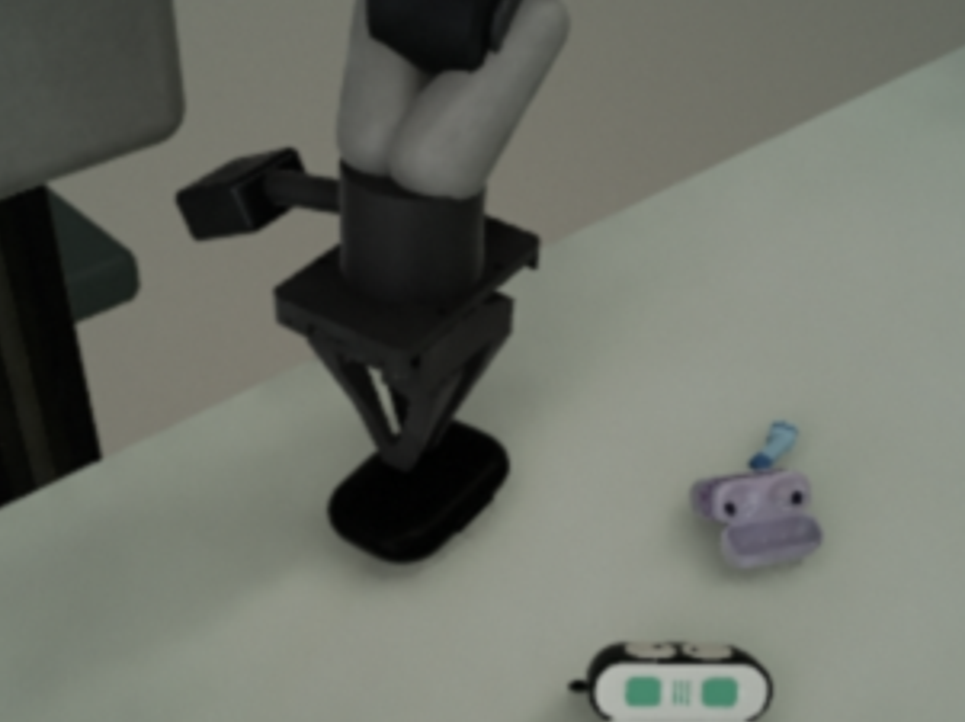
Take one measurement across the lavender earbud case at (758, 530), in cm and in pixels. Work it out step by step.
Actual size ≈ 4.3 cm
Edges: (749, 471), (764, 564)
Size in the image = √((764 − 749)² + (564 − 471)²) = 94 px
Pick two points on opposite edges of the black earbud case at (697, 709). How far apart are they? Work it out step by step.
Actual size ≈ 7.0 cm
Edges: (593, 709), (769, 709)
Size in the image = 769 − 593 = 176 px
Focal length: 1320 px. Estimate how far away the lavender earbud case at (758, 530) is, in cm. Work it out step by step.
Distance = focal length × actual size / size in the image = 1320 × 4.3 / 94 = 60.4 cm
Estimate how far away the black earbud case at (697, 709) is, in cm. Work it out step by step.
Distance = focal length × actual size / size in the image = 1320 × 7.0 / 176 = 52.5 cm
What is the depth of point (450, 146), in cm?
46.9
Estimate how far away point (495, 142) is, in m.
0.475
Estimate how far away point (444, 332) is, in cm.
50.7
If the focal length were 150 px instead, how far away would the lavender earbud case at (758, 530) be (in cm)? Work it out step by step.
Distance = focal length × actual size / size in the image = 150 × 4.3 / 94 = 6.9 cm
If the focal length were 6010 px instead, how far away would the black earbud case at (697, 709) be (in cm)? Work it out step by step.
Distance = focal length × actual size / size in the image = 6010 × 7.0 / 176 = 239.0 cm
